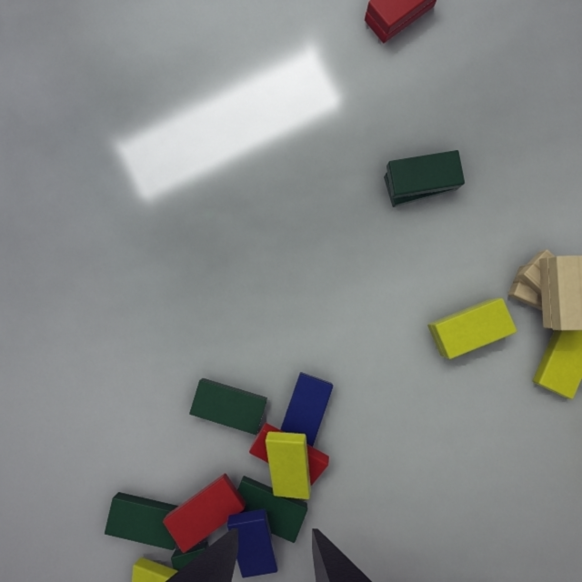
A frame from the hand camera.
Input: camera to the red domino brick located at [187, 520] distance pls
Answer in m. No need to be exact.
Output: 0.19
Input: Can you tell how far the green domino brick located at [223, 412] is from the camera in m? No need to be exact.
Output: 0.20
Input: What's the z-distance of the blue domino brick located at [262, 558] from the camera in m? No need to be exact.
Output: 0.19
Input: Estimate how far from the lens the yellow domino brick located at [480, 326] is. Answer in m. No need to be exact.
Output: 0.19
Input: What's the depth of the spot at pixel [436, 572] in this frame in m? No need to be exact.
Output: 0.20
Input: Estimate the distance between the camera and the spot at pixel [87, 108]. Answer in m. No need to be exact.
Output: 0.22
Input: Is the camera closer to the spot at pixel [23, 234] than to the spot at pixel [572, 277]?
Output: No.
